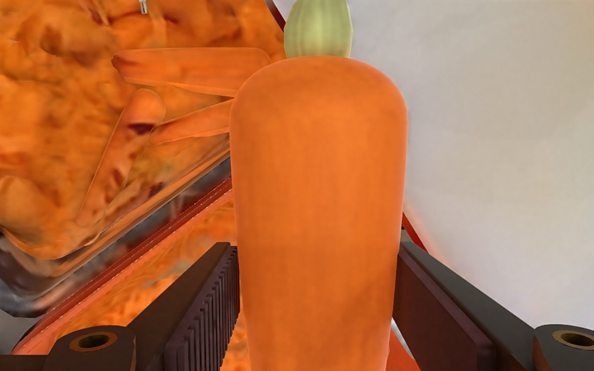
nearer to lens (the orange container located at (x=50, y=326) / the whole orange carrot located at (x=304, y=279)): The whole orange carrot.
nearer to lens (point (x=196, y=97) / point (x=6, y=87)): Point (x=6, y=87).
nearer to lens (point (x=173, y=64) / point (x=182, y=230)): Point (x=182, y=230).
